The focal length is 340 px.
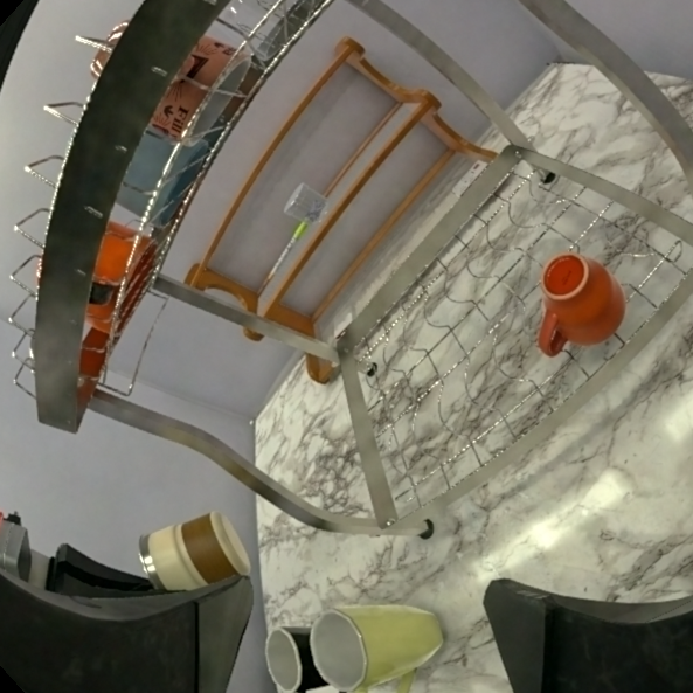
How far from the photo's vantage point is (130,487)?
60.3 cm

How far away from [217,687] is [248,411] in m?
0.91

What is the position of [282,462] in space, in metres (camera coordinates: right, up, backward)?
(-0.137, -0.239, -0.676)

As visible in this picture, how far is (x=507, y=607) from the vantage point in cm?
7.7

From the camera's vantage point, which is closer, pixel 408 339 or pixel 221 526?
pixel 221 526

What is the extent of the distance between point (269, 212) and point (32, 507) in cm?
76.3

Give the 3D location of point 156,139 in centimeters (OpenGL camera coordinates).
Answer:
(-13.8, 14.4, -18.5)

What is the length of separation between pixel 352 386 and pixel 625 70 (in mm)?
421

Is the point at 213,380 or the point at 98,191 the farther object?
the point at 213,380

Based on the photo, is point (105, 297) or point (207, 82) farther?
point (105, 297)

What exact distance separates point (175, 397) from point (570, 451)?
0.91m

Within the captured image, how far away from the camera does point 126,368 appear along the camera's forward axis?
778mm

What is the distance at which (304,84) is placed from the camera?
1.503ft

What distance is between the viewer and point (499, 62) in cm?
44.2

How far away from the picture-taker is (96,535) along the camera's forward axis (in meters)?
0.48

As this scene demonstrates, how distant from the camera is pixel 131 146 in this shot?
3.57 inches

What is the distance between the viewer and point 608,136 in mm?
286
